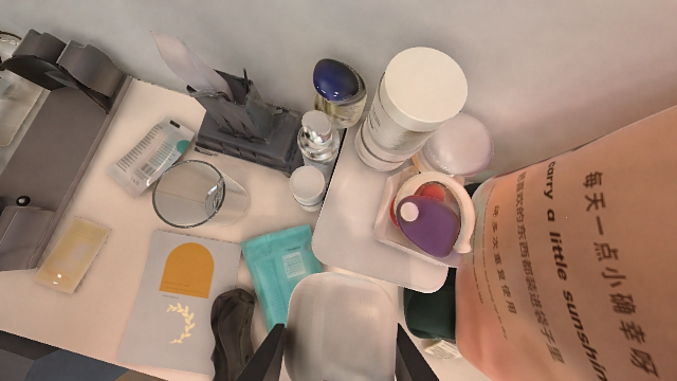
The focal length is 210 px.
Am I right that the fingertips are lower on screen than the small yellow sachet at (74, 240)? yes
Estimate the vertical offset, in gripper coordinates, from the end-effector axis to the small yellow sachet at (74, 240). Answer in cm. down: 7.5cm
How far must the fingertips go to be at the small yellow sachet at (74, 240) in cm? 42.3cm
